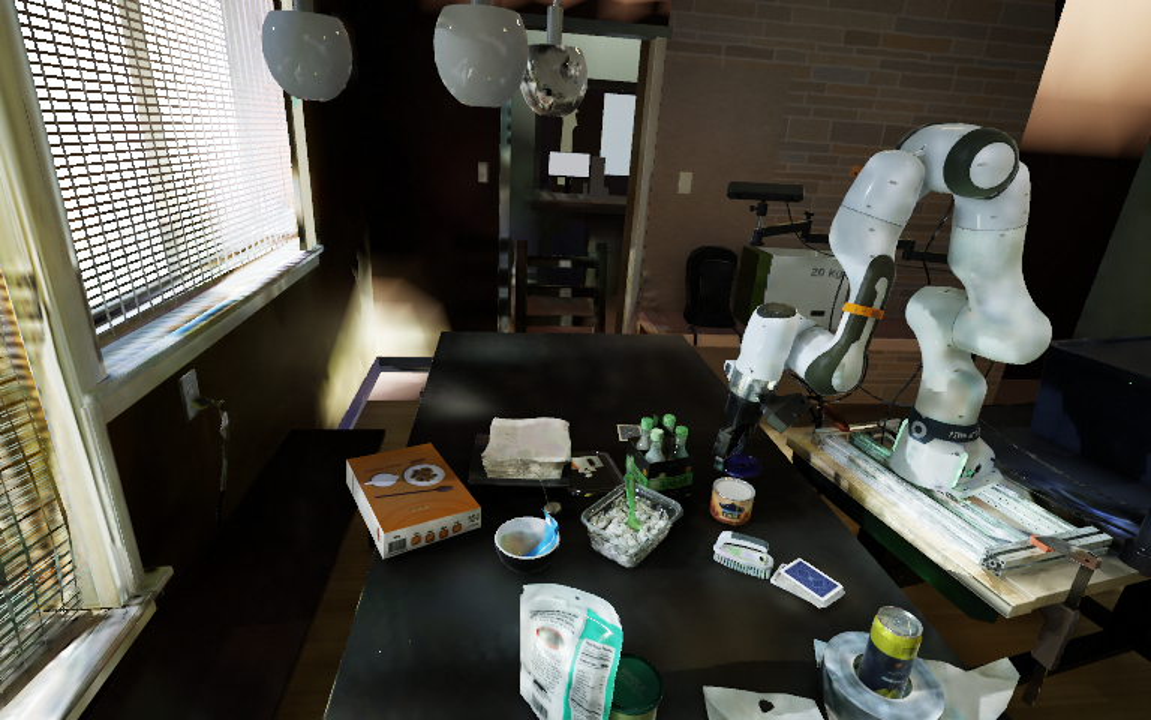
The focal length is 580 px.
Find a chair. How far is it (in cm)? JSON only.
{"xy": [601, 284], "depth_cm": 258.5}
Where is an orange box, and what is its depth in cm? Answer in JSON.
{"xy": [403, 497], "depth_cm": 115.2}
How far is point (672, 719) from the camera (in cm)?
79.6
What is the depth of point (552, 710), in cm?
76.2
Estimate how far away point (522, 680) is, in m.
0.804
